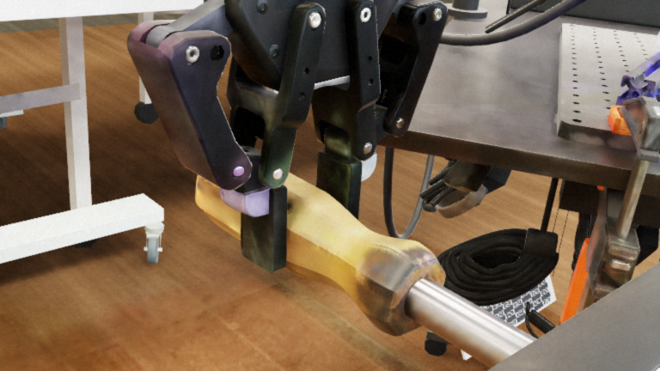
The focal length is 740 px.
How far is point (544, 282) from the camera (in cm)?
119.5
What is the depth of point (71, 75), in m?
1.700
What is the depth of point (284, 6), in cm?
25.4
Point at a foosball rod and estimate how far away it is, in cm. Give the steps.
Pixel: (389, 285)
Endpoints: (370, 321), (420, 244)
Size in the image = √((420 − 370)² + (321 − 244)²) = 92 px
Physical size ≈ 3.4 cm
Depth = focal length × physical size ÷ size in the image = 740 × 3.4 ÷ 92 = 27.3 cm
